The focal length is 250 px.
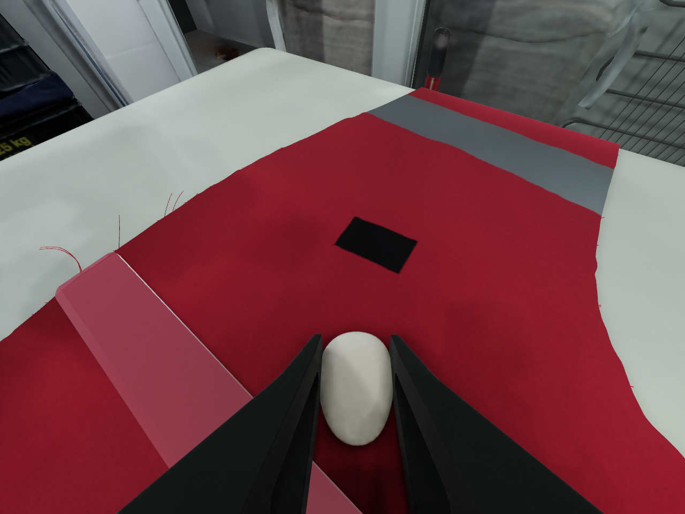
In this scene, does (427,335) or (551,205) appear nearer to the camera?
(427,335)

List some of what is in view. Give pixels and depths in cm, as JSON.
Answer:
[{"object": "translucent pink strip", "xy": [170, 397], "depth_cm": 10.3}]

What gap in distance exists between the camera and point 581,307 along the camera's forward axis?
0.387 ft

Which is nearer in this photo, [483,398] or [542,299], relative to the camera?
[483,398]

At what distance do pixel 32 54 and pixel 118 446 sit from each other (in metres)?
1.173

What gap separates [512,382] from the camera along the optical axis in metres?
0.103

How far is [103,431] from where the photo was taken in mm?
100

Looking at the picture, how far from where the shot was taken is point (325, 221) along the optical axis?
0.506 ft

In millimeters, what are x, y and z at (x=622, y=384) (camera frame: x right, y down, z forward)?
(113, 52, 100)

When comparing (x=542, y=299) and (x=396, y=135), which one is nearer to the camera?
(x=542, y=299)

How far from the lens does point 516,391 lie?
101mm

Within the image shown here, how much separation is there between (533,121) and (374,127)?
12.8 cm

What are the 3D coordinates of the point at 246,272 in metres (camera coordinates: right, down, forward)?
(-0.053, 0.008, 0.137)

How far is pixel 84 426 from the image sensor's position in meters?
0.102

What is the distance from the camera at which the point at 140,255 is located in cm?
14.8

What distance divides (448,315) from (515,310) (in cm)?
3.2

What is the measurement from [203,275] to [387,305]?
0.335 ft

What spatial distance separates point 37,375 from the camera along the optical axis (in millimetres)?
114
